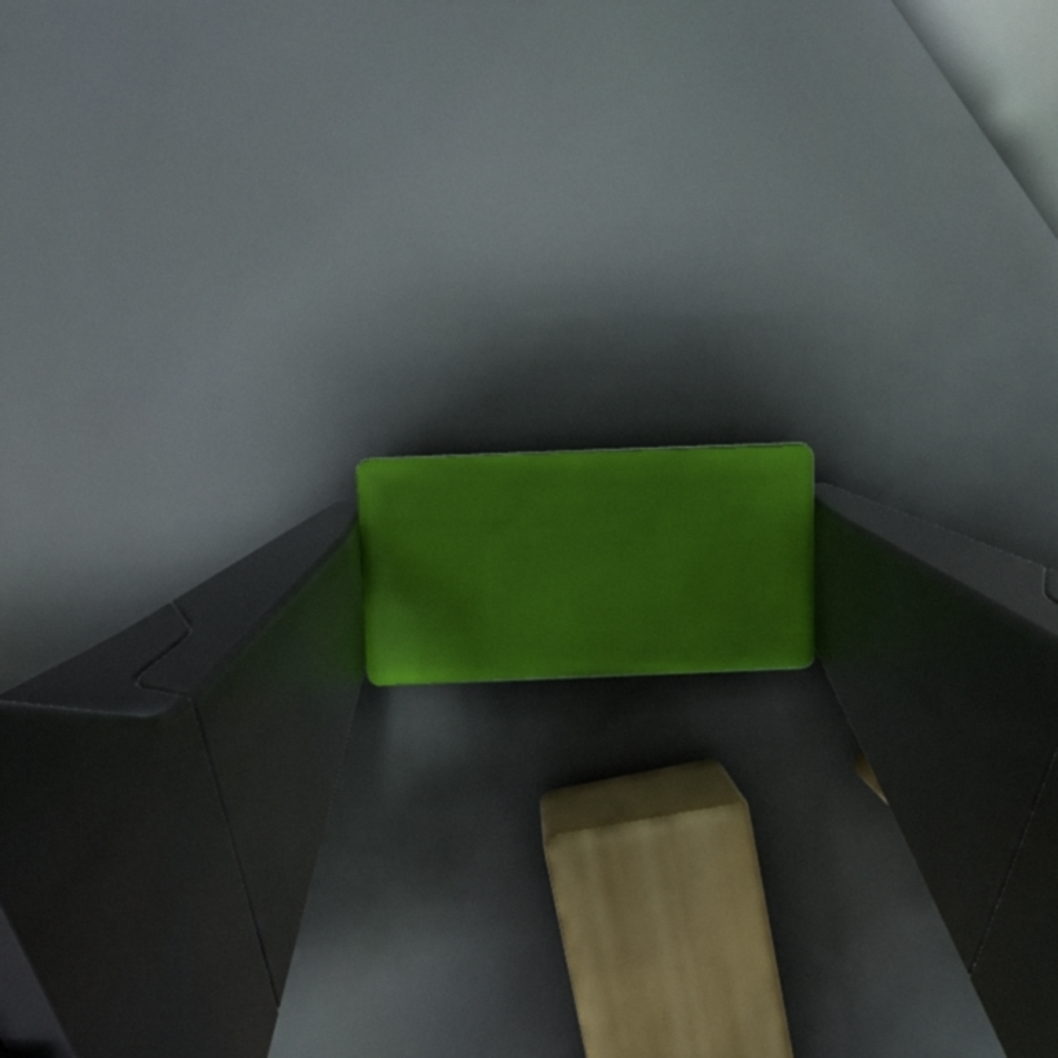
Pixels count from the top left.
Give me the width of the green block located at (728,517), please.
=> Approximately 28 mm.
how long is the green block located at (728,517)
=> Approximately 55 mm.
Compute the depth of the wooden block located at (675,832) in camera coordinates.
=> Approximately 104 mm.
